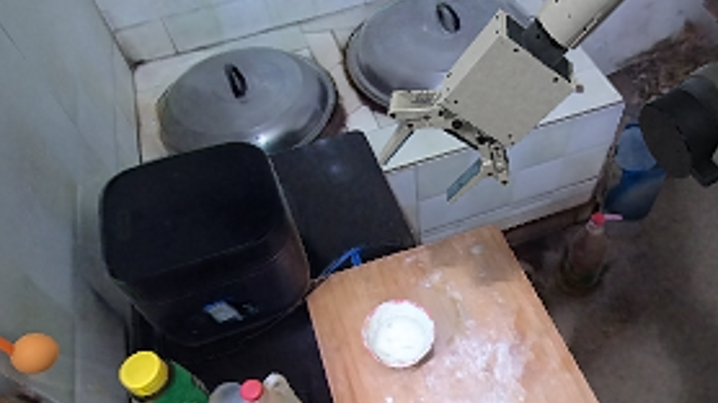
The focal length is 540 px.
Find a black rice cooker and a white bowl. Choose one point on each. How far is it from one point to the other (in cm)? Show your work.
Black rice cooker: pixel (197, 280), depth ≈ 82.5 cm
White bowl: pixel (414, 334), depth ≈ 90.1 cm
Offset across the image ≈ 34.5 cm
Depth offset = 90.1 - 82.5 = 7.6 cm
Total distance = sqrt(offset across the image^2 + depth offset^2) = sqrt(34.5^2 + 7.6^2) = 35.3 cm
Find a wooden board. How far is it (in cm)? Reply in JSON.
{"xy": [520, 399], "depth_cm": 85.7}
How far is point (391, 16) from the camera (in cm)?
148.9
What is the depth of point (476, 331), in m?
0.930
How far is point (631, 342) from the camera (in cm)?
177.1
